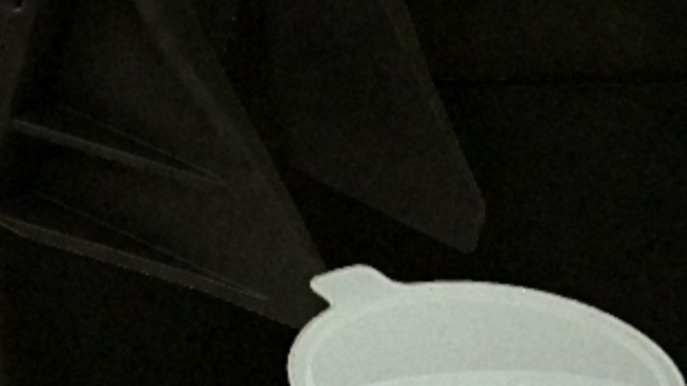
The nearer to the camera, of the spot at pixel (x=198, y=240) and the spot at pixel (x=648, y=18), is the spot at pixel (x=198, y=240).
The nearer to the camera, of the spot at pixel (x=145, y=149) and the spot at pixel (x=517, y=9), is the spot at pixel (x=145, y=149).
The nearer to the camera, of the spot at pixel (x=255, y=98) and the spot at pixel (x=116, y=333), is the spot at pixel (x=255, y=98).
